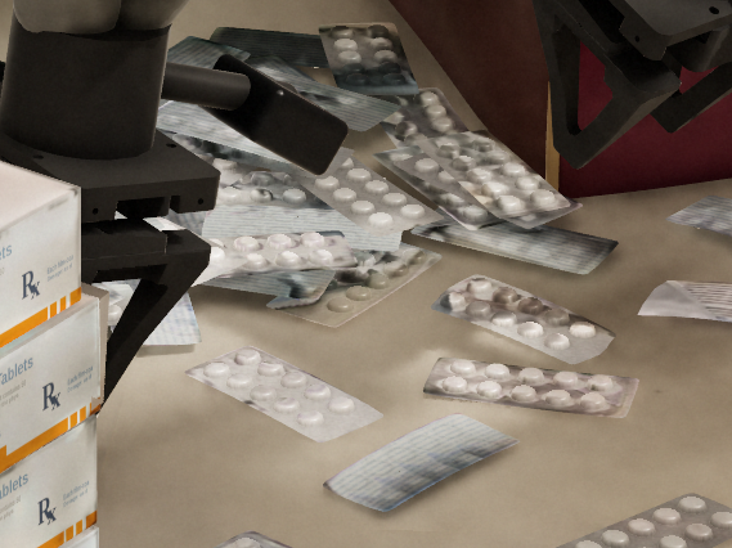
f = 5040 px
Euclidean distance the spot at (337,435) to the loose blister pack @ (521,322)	0.12 m
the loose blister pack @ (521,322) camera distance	2.00 m
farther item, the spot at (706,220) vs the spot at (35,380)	the spot at (706,220)
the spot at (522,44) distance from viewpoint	2.11 m
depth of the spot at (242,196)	2.08 m
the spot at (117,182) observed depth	1.78 m
